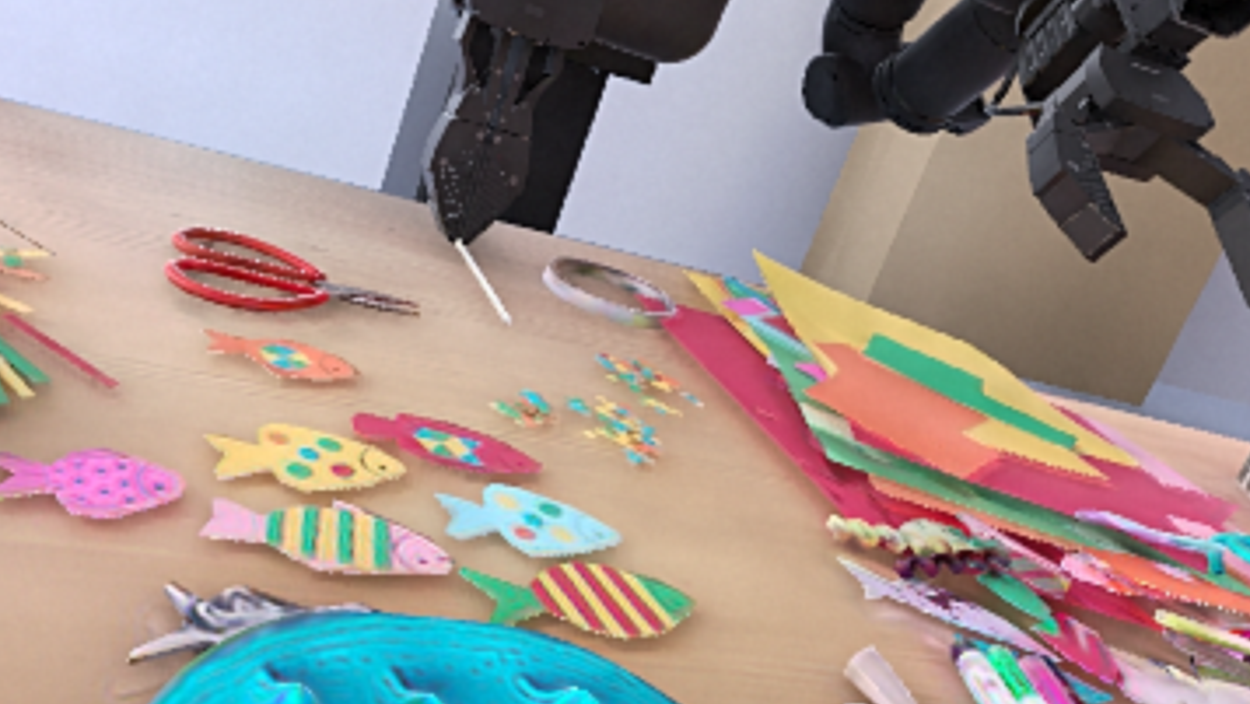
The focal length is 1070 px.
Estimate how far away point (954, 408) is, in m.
0.643
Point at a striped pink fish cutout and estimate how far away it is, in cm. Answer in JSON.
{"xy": [341, 530], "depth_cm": 33.2}
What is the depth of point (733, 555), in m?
0.408
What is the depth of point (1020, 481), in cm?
54.7
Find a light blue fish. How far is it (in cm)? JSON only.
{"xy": [519, 509], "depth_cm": 38.1}
